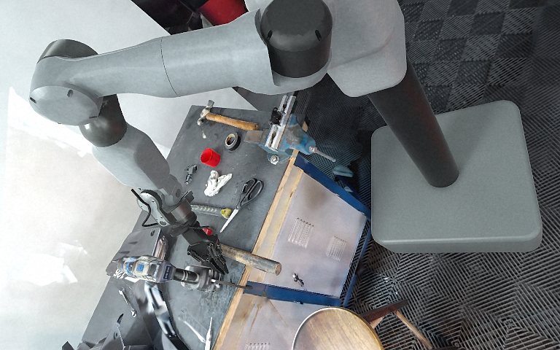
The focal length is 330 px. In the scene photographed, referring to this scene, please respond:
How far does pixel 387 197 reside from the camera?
1.433 meters

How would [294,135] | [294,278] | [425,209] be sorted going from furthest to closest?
[425,209]
[294,278]
[294,135]

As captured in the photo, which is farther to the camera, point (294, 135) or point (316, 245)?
point (316, 245)

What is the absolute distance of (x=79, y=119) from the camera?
1.626 feet

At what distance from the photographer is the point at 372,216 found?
4.743 ft

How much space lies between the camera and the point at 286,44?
43.4 cm

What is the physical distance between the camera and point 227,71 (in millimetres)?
467

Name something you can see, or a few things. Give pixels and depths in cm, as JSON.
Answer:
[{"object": "grey cordless drill", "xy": [161, 270], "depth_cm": 77.1}, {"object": "red faced mallet", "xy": [262, 263], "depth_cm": 85.5}, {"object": "blue bench vise", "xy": [278, 156], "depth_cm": 97.7}, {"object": "scissors", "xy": [247, 194], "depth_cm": 99.4}, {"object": "wooden stool", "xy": [353, 335], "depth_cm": 86.6}]

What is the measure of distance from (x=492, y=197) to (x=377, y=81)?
0.801 metres

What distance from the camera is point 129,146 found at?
606mm

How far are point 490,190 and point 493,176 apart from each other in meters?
0.058

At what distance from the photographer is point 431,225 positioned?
4.229ft

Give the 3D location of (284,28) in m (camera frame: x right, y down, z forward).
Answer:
(0.005, -0.192, 0.433)

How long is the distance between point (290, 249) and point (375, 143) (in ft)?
2.348

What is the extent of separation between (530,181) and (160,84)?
1260 mm

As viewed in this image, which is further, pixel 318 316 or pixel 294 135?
pixel 318 316

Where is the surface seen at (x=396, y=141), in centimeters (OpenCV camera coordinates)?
(53.1, -15.5, 151.0)

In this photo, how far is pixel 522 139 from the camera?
1.220 meters
